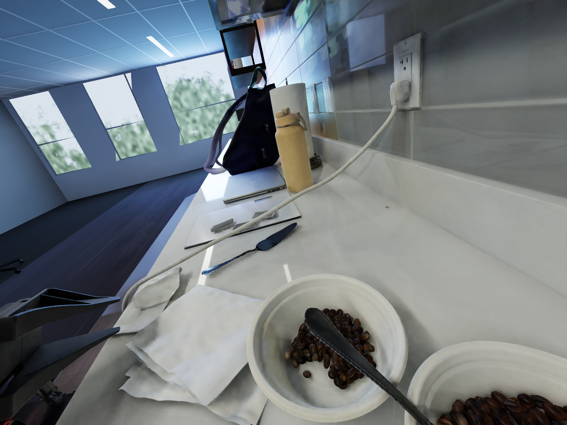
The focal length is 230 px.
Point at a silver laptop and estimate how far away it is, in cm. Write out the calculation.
Location: (254, 187)
Endpoints: (225, 191), (280, 176)
Apparent span = √((280 − 225)² + (191 − 176)²) = 57 px
True span ≈ 22.6 cm
Distance from the camera = focal length × true span / apparent span = 230 × 22.6 / 57 = 91.2 cm
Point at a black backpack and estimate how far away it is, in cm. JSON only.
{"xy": [253, 142], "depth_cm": 105.1}
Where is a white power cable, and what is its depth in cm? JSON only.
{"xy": [293, 198], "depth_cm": 45.8}
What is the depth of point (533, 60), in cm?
24.6
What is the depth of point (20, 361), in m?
0.236
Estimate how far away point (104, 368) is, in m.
0.306
